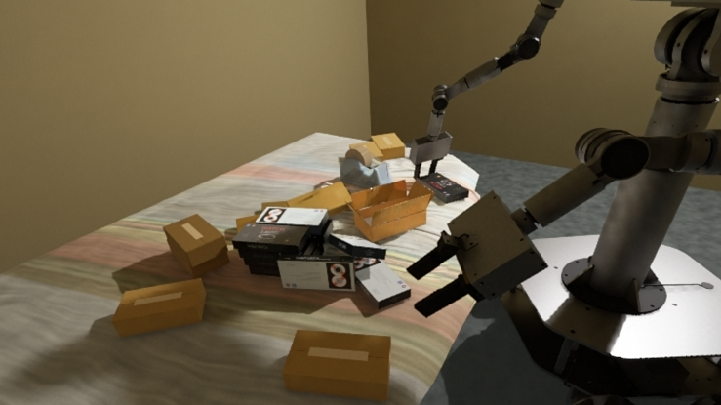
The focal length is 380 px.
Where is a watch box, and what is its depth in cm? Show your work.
Pixel: (318, 271)
Endpoints: (280, 270), (355, 273)
Apparent size = √((355 - 280)² + (273 - 270)²) = 75 px
Physical size ≈ 20.2 cm
Distance = focal length × physical size / apparent size = 380 × 20.2 / 75 = 102.3 cm
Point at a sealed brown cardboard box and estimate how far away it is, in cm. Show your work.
Pixel: (333, 354)
Endpoints: (285, 360), (390, 368)
Apparent size = √((390 - 285)² + (368 - 360)²) = 105 px
Physical size ≈ 20.5 cm
Distance = focal length × physical size / apparent size = 380 × 20.5 / 105 = 74.2 cm
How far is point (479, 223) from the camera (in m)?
0.53
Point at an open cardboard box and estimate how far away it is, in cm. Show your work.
Pixel: (410, 203)
Endpoints: (355, 220), (434, 194)
Apparent size = √((434 - 355)² + (220 - 194)²) = 83 px
Physical size ≈ 26.0 cm
Distance = focal length × physical size / apparent size = 380 × 26.0 / 83 = 119.0 cm
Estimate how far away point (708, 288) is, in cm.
103.7
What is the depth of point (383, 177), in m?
1.47
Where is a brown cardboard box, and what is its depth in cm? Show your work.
Pixel: (194, 229)
Endpoints: (174, 248), (217, 229)
Apparent size = √((217 - 174)² + (248 - 229)²) = 47 px
Physical size ≈ 14.2 cm
Distance = focal length × physical size / apparent size = 380 × 14.2 / 47 = 114.8 cm
